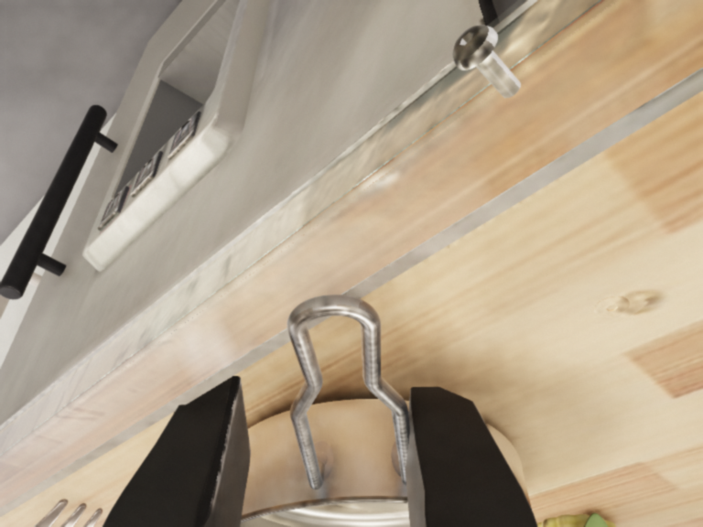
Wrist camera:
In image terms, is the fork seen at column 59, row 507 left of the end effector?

Yes

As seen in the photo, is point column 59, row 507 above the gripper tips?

No

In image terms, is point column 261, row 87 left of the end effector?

Yes

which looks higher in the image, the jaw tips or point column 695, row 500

The jaw tips

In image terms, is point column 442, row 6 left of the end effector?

No

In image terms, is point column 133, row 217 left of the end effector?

Yes

